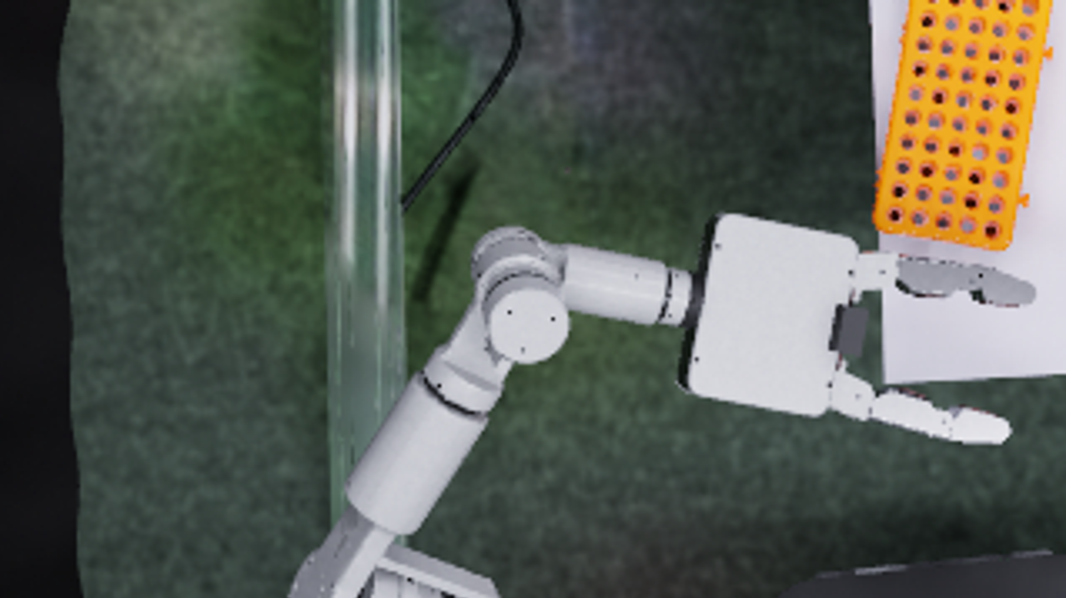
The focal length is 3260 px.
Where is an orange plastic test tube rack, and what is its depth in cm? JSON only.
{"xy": [957, 85], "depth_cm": 292.0}
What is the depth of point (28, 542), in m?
3.481
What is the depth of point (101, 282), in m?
3.659
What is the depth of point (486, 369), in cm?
266.9
